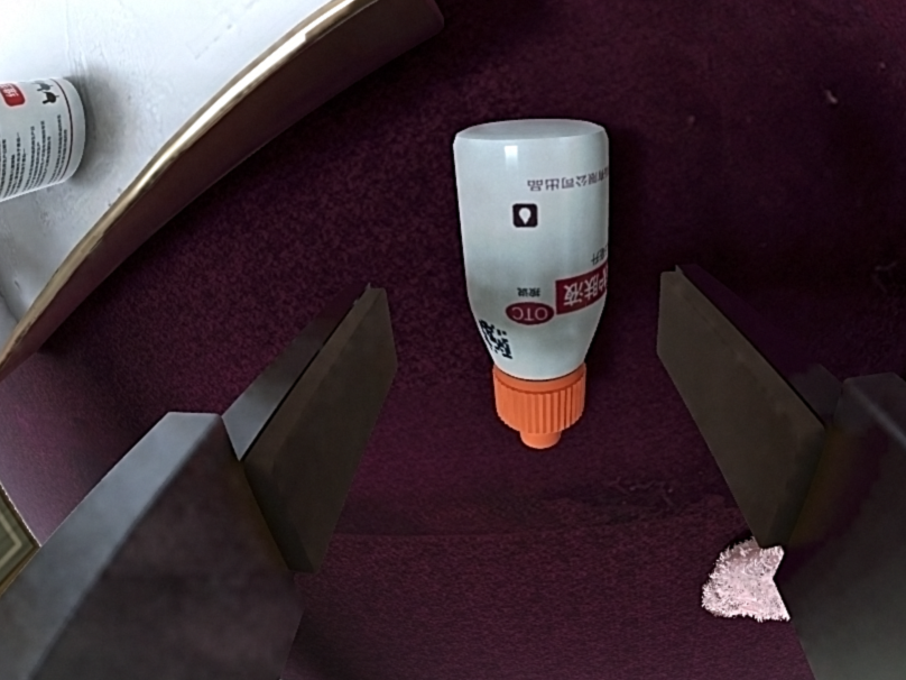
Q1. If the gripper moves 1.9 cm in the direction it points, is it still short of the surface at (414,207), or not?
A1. Yes

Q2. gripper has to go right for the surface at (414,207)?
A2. No

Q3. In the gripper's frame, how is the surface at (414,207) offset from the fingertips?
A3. Left 2.5 cm; up 1.2 cm; forward 3.7 cm

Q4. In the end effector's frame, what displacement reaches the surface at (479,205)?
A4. Left 0.8 cm; up 1.8 cm; forward 0.6 cm

